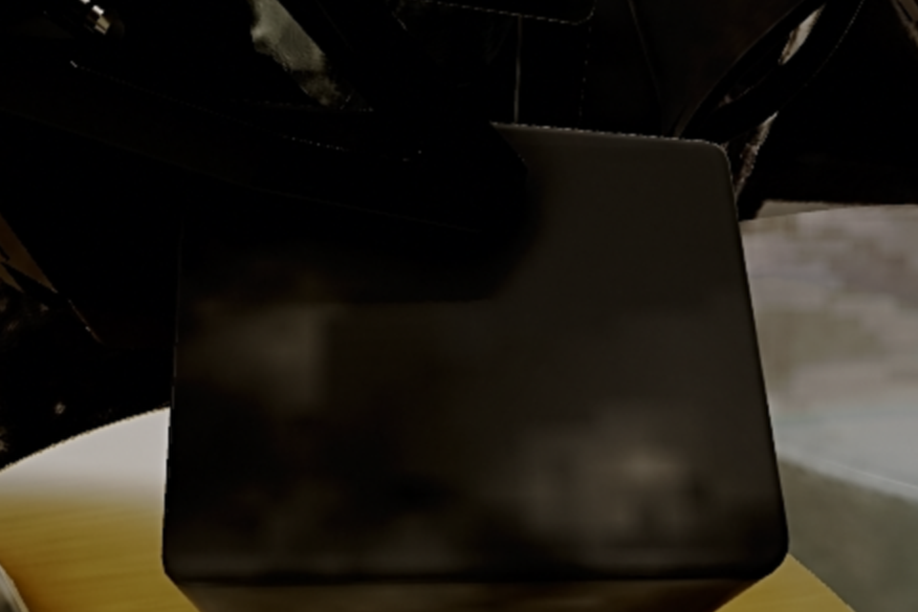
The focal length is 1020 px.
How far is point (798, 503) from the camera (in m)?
1.03
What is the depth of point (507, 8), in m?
0.73
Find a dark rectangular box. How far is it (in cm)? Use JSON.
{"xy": [639, 444], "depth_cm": 13.7}
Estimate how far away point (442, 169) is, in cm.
14.6
